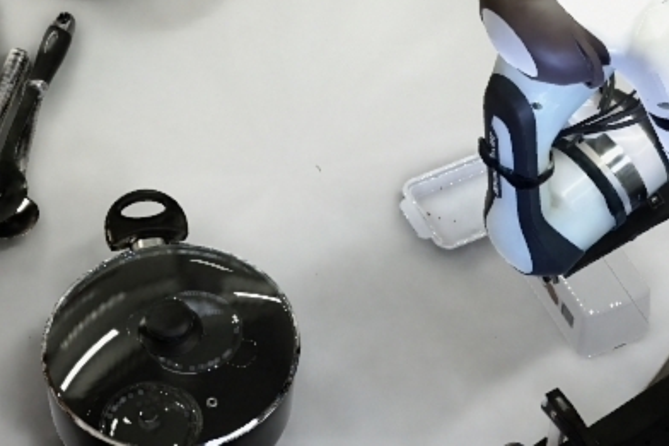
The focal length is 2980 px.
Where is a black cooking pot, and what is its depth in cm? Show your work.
Position in the image: (115, 228)
Opposite edges: (104, 224), (184, 212)
Size in the image = sqrt((184 - 104)^2 + (224 - 212)^2) = 81 px
Real size: about 8.0 cm
Depth = focal length * real size / size in the image = 2980 * 8.0 / 81 = 294.3 cm
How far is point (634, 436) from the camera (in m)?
2.82
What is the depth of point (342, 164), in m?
3.16
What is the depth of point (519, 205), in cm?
263.5
